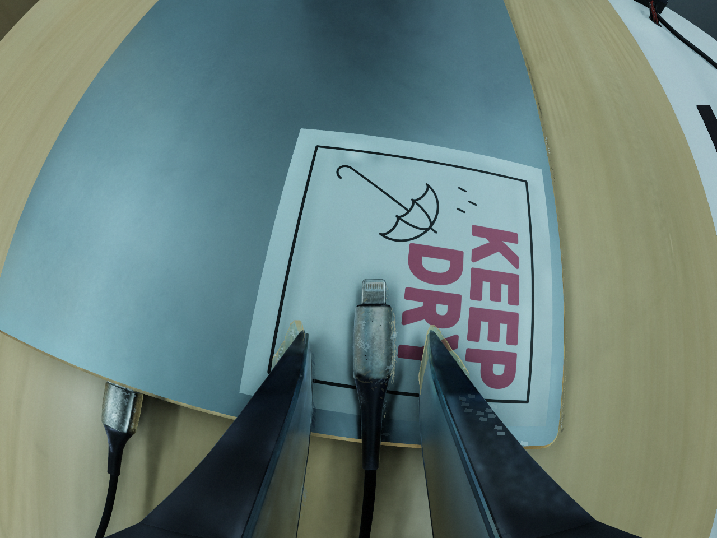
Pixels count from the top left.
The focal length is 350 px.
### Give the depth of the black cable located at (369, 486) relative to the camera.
about 7.8 cm

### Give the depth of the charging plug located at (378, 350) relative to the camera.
about 8.6 cm

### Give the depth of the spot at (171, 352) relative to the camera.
about 9.1 cm

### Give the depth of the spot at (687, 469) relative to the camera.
about 9.3 cm

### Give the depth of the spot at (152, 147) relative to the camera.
about 11.4 cm

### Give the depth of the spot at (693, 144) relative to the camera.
about 16.6 cm

